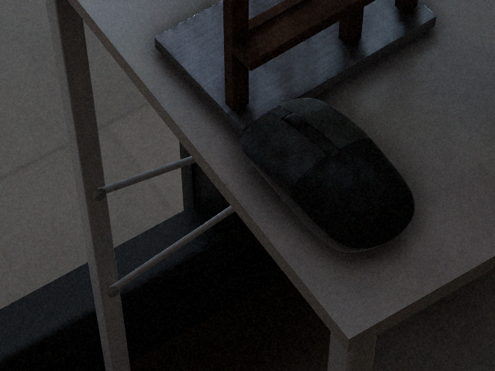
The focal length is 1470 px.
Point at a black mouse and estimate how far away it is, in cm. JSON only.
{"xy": [327, 185], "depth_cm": 82.3}
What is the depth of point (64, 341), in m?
1.53
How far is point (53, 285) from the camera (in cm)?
154.6
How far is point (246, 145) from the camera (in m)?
0.86
